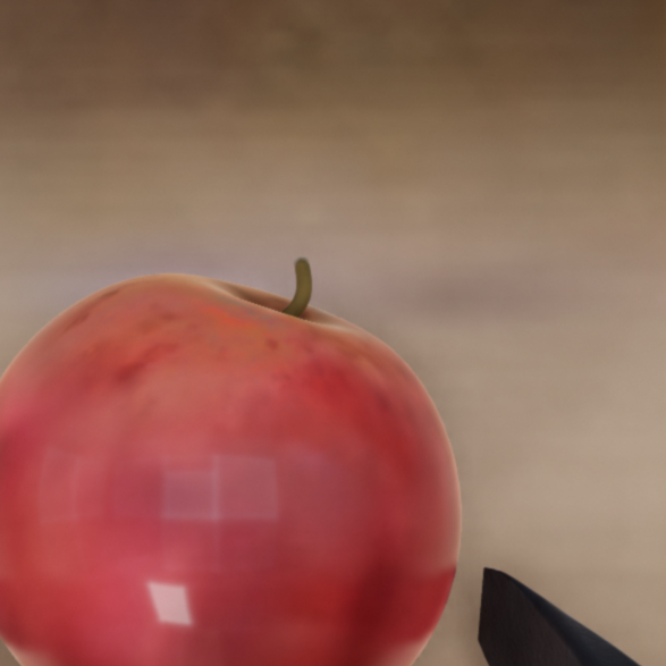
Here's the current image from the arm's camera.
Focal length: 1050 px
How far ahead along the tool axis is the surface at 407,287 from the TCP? Approximately 56 mm.
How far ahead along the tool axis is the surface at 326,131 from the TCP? Approximately 73 mm.
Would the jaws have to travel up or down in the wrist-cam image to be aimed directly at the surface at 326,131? Up.
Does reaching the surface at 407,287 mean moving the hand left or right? Right.
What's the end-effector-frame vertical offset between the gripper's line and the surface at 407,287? Up: 42 mm.
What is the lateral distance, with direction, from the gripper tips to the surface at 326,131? Right: 21 mm.
